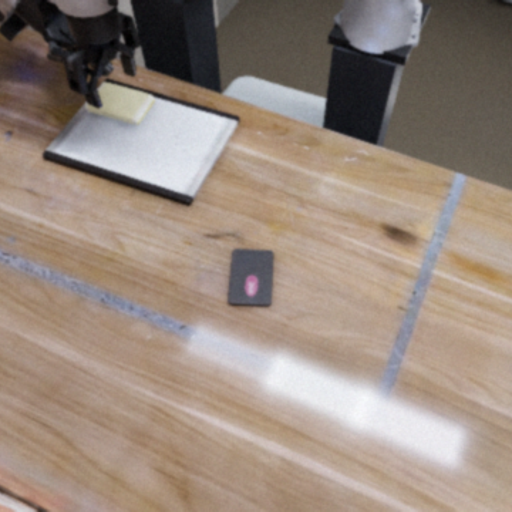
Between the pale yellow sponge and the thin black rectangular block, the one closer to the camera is the thin black rectangular block.
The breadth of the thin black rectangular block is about 64 millimeters.
